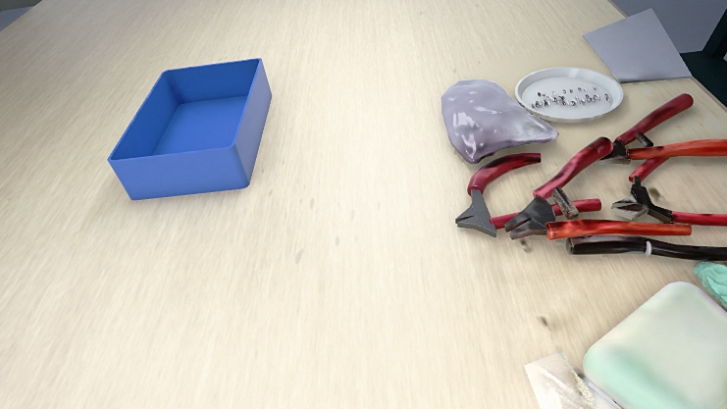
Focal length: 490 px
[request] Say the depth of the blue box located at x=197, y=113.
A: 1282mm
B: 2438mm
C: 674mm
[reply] C
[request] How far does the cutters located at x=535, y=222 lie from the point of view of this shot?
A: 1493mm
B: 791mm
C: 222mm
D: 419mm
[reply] D
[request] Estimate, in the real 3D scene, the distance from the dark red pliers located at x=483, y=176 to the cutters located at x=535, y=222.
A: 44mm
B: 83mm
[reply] B
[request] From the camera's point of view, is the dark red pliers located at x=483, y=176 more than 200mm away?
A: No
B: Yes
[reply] B
